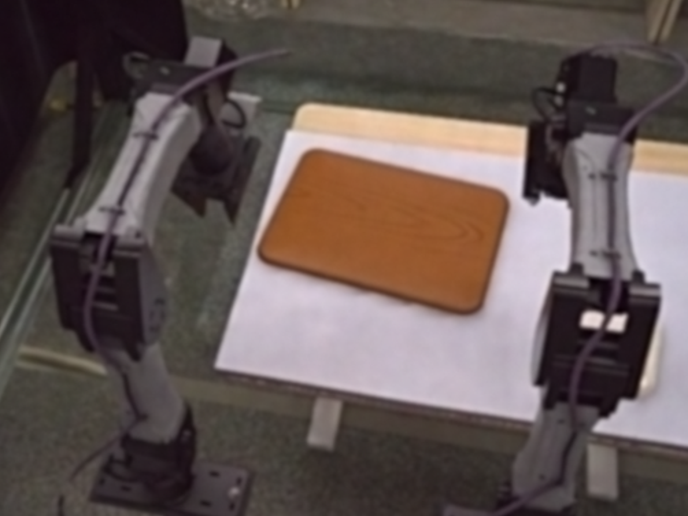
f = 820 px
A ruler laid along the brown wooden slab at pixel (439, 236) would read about 1.2 feet.
